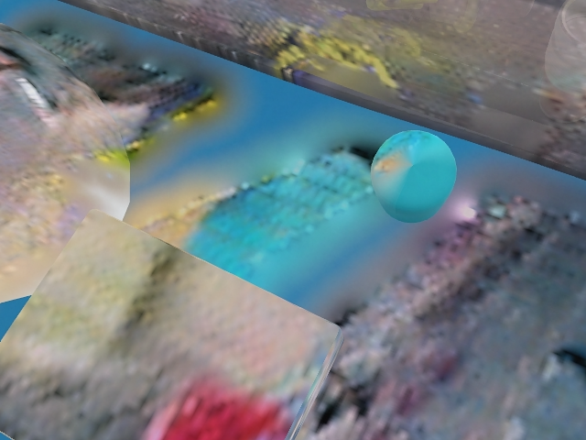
Q: I want to know how far the spot at pixel [88, 1] is from the spot at pixel [306, 75]. Measure in cm. Number only.
A: 34.2
Q: Estimate the distance from the camera to the spot at pixel [280, 73]. Measure in cm. Number only.
A: 78.4
Q: From this vantage point, how far off is the spot at pixel [375, 107], in cm? Number only.
A: 74.8
Q: If you measured straight from the spot at pixel [438, 206] to the spot at pixel [438, 147] with a ruler, what would you get, in cm? Number only.
A: 6.1
Q: Say the depth of the spot at pixel [391, 168]. Measure in cm. Number only.
A: 65.2
Q: Of the spot at pixel [438, 147] and the spot at pixel [88, 1], which sits deeper in the scene?
A: spot at pixel [88, 1]
